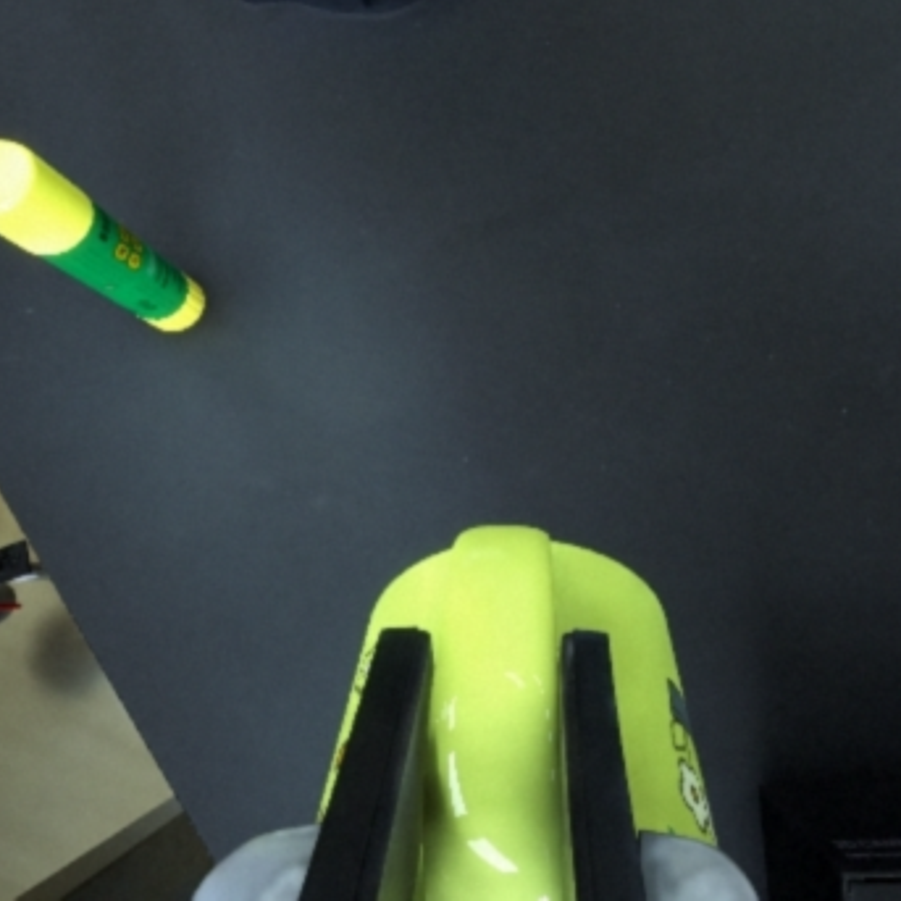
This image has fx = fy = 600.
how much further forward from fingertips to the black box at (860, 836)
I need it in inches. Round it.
about 2 inches
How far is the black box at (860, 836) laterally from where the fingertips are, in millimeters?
right: 121 millimeters
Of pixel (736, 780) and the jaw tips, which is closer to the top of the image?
the jaw tips
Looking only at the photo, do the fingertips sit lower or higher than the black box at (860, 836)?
higher
